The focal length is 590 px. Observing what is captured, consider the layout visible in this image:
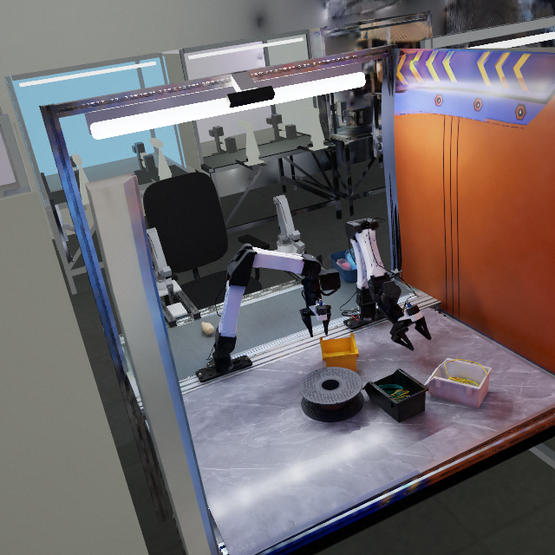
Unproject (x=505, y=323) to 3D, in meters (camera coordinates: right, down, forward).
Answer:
(0.798, 0.163, 2.062)

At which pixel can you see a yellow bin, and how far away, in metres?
[345, 347], 2.118 metres

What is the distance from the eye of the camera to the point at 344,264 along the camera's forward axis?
8.822ft

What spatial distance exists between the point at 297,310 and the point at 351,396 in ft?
2.47

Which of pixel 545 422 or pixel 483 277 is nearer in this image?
pixel 545 422

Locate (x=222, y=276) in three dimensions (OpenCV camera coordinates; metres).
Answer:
(-0.339, -0.008, 3.619)

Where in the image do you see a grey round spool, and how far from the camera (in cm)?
[326,386], 186.6 cm

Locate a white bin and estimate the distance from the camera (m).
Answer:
(459, 391), 1.755 m

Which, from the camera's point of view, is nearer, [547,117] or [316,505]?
[316,505]

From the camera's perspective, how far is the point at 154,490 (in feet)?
8.01

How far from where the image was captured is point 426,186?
2.26 m

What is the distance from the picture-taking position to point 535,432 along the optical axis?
1675 millimetres

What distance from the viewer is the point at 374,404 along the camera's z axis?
182.5 centimetres

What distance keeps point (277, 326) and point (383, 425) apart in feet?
2.46

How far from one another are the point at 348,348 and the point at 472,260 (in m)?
0.55

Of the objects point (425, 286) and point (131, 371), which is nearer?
point (131, 371)

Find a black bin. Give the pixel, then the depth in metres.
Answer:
[412,402], 1.724 metres

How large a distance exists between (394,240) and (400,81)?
2.182 ft

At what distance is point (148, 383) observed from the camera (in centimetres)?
106.6

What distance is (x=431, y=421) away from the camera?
1718 mm

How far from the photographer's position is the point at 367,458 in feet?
5.30
